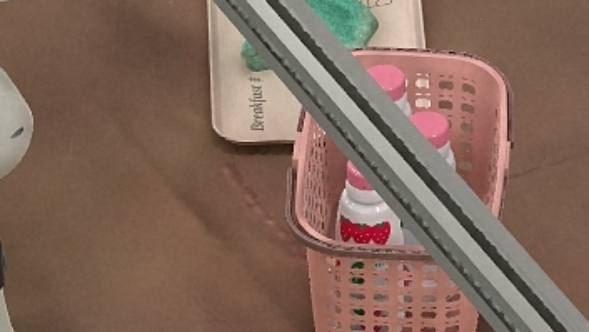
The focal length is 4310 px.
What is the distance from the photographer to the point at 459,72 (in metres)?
4.112

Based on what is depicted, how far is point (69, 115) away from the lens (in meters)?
4.320

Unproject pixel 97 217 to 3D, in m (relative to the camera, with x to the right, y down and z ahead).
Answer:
(-0.192, 0.050, 4.197)

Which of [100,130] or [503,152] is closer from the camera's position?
[503,152]

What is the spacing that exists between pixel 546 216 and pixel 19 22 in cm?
61.7

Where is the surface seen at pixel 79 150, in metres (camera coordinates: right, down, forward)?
(-0.213, -0.015, 4.277)

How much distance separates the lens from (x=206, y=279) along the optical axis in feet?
13.529

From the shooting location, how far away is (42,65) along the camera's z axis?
438.3 centimetres

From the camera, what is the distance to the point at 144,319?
13.386 ft

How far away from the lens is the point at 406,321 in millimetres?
3974

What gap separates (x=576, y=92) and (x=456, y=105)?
242mm

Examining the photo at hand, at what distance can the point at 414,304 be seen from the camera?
12.985 feet

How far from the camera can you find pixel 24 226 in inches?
164.92

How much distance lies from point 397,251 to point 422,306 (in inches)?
3.50

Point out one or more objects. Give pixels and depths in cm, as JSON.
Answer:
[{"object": "pink basket", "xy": [453, 317], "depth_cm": 397.2}]

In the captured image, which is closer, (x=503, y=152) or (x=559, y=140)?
(x=503, y=152)

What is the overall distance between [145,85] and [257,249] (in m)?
0.281
